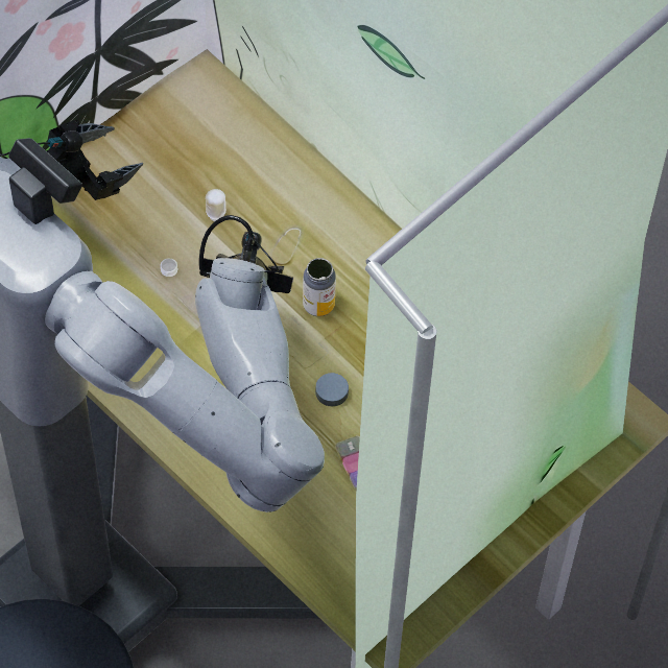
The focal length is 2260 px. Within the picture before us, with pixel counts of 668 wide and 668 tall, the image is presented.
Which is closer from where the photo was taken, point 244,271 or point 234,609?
point 244,271

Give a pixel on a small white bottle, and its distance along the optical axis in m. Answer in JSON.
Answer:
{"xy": [217, 209], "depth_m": 3.684}

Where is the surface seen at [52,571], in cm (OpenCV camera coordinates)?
(-48.0, 40.5, 385.6)

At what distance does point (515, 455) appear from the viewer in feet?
10.740

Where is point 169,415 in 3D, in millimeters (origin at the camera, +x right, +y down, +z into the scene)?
(-220, 110, 3022)

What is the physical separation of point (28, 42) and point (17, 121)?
173 millimetres

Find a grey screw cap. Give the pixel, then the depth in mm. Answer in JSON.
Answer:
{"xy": [336, 383], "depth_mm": 3551}

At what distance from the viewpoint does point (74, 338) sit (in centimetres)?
299.1

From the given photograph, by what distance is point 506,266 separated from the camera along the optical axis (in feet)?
9.089

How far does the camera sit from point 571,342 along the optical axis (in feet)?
10.359

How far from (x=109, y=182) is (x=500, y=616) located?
1.217 m

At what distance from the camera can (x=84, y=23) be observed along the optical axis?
3.536 metres

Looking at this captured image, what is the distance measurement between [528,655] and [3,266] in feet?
5.037

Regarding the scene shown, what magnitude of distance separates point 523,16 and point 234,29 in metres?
0.869

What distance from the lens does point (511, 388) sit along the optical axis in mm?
3097

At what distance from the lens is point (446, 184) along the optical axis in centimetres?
348.3

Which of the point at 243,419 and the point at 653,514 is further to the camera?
the point at 653,514

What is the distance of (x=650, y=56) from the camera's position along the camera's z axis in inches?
105.14

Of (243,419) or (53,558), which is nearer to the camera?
(243,419)
